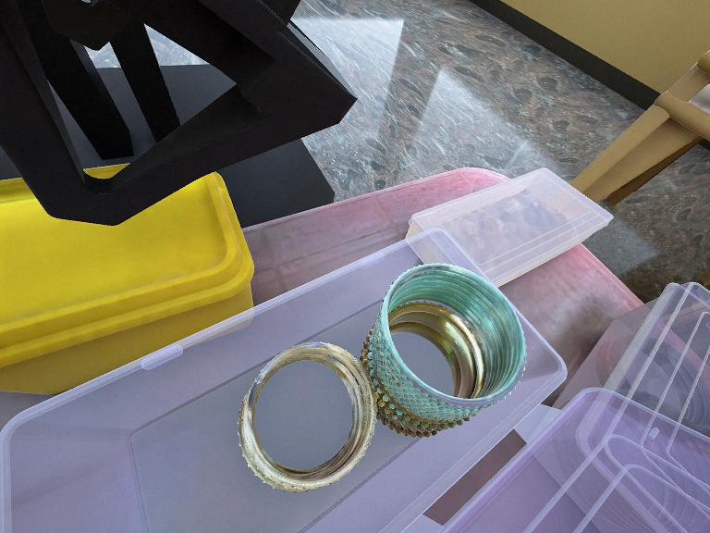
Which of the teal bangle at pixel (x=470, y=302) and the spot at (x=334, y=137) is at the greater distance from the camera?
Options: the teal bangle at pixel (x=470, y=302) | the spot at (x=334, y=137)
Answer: the spot at (x=334, y=137)
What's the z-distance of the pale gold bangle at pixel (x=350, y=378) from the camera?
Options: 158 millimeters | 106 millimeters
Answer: 158 millimeters
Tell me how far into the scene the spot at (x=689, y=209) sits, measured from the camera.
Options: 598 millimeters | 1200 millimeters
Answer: 1200 millimeters
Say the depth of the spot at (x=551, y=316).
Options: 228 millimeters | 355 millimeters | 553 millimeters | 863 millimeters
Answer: 228 millimeters
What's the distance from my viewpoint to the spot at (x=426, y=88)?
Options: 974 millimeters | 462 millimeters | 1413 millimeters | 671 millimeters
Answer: 1413 millimeters
